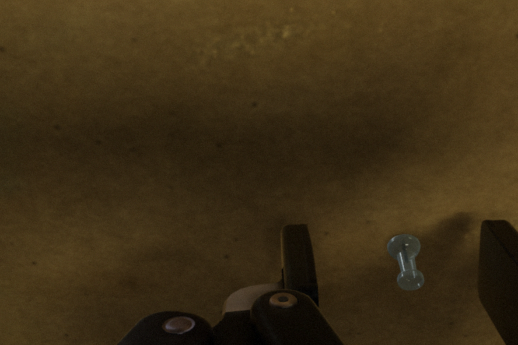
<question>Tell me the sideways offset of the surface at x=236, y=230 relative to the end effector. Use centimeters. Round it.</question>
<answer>Estimate: 4 cm left.</answer>
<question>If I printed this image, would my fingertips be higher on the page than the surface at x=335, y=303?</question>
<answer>Yes.</answer>
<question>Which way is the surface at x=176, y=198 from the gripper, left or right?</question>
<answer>Left for the surface at x=176, y=198.</answer>
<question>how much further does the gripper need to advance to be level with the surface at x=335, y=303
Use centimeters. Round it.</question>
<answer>Roughly 3 cm.</answer>
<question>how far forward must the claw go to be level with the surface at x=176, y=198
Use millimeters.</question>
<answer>9 mm or so.</answer>
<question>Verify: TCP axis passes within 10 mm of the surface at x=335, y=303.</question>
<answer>No</answer>
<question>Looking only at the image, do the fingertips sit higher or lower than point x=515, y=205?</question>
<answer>In the image, the fingertips appear lower than point x=515, y=205.</answer>
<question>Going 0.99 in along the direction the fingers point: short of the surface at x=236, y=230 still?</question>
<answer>No</answer>
